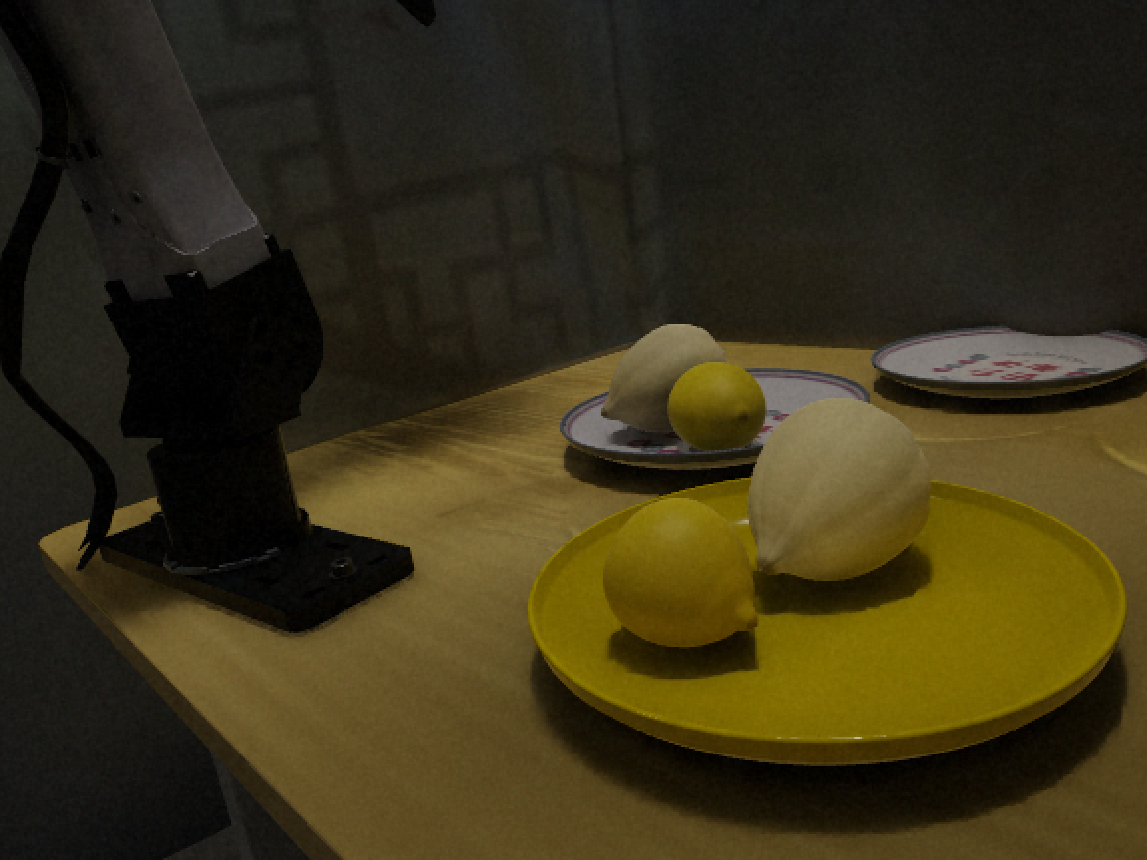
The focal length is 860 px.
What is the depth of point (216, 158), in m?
0.400
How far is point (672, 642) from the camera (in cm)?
29.4
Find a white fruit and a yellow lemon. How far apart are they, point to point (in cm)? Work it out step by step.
White fruit: pixel (855, 486), depth ≈ 31.0 cm
Yellow lemon: pixel (682, 542), depth ≈ 28.9 cm
Gap in the image plane ≈ 6.7 cm
Depth gap = 31.0 - 28.9 = 2.1 cm
Total distance = sqrt(gap in the image plane^2 + depth gap^2) = sqrt(6.7^2 + 2.1^2) = 7.0 cm
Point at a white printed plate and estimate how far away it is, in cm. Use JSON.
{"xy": [1028, 355], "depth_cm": 64.6}
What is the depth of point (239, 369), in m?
0.400
